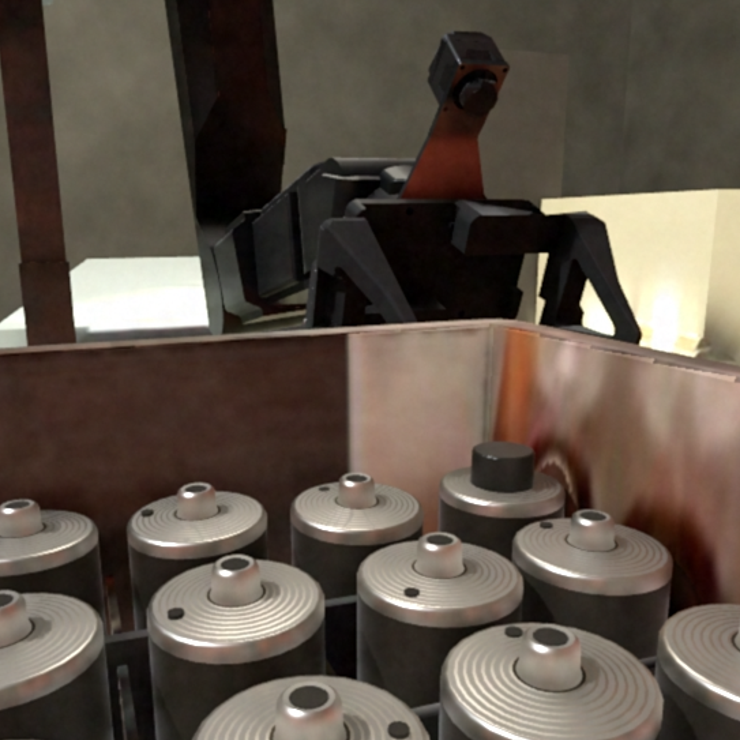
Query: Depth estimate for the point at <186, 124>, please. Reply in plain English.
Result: About 0.699 m from the camera.
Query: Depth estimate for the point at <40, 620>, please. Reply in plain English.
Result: About 0.134 m from the camera.
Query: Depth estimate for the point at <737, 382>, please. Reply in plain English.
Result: About 0.157 m from the camera.
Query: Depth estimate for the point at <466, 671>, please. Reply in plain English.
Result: About 0.121 m from the camera.
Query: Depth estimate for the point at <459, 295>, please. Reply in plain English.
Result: About 0.408 m from the camera.
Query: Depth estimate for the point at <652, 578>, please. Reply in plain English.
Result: About 0.156 m from the camera.
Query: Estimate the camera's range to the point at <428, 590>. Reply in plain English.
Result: It's about 0.147 m away.
